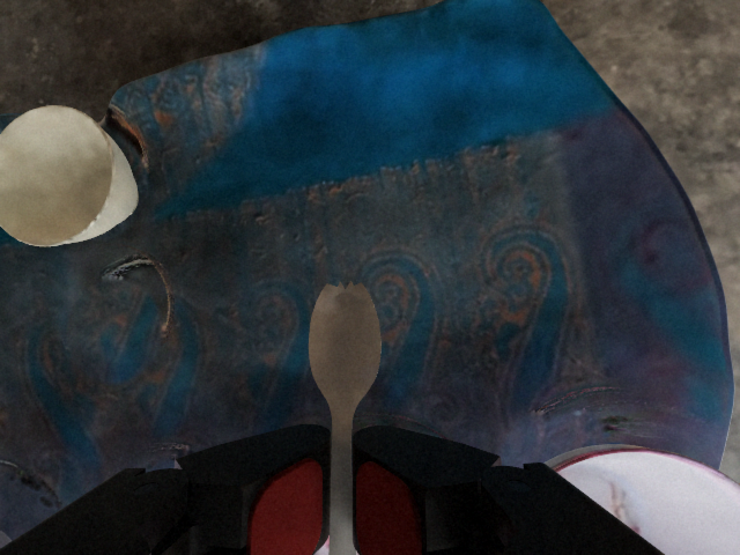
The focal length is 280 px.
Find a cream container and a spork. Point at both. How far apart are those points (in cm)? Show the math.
Cream container: pixel (46, 158), depth ≈ 21.3 cm
Spork: pixel (341, 313), depth ≈ 13.8 cm
Difference in the image plane ≈ 25.7 cm
Depth difference = 21.3 - 13.8 = 7.5 cm
Distance = sqrt(difference in the image plane^2 + depth difference^2) = sqrt(25.7^2 + 7.5^2) = 26.8 cm
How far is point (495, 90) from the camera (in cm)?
20.4
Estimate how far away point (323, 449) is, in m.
0.11
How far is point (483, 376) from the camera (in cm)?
20.6
